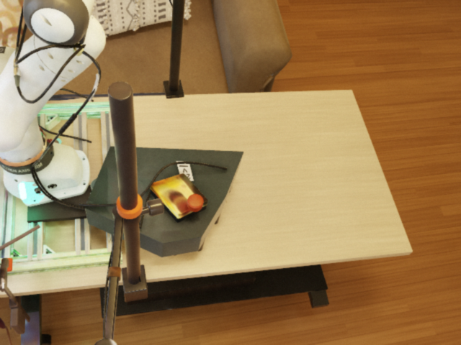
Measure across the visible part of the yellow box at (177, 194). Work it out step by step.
Physical size ≈ 11.5 cm
Endpoints: (164, 179), (194, 214)
Apparent size = √((194 − 164)² + (214 − 179)²) = 46 px
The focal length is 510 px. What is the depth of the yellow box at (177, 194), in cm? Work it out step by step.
Depth = focal length × physical size ÷ apparent size = 510 × 11.5 ÷ 46 = 127.5 cm
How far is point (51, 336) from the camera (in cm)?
189.3
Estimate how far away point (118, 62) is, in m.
2.035
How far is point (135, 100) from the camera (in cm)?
162.1
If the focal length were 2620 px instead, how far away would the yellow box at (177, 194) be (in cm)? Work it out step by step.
Depth = focal length × physical size ÷ apparent size = 2620 × 11.5 ÷ 46 = 655.0 cm
